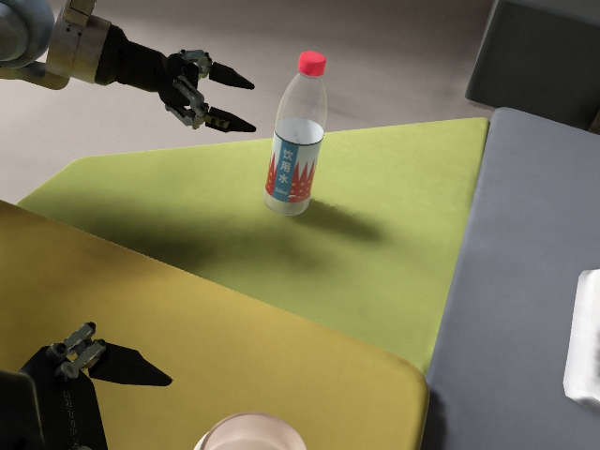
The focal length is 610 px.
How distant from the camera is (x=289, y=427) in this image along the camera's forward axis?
0.45 meters

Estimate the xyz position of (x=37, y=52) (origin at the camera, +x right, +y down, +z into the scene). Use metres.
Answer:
(-0.287, -0.189, 0.670)

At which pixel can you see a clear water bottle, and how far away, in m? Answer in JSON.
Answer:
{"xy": [296, 117], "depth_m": 0.750}

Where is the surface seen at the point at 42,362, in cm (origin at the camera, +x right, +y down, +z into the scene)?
(-13.8, 7.4, 32.8)

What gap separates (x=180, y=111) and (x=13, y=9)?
0.20 m

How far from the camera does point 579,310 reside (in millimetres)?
796

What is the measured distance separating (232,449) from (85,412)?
0.19 meters

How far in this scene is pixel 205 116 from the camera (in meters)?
0.70

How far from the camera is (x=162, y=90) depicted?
70.3 centimetres

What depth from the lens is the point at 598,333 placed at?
2.491 feet

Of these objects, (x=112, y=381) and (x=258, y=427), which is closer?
(x=112, y=381)

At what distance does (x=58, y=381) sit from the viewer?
32.4 centimetres

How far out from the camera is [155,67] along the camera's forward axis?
2.308 ft

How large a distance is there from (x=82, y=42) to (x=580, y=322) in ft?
2.25

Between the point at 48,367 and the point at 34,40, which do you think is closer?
the point at 48,367

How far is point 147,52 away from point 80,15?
81 mm

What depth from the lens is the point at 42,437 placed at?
29.0 cm

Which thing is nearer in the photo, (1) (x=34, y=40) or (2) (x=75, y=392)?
(2) (x=75, y=392)
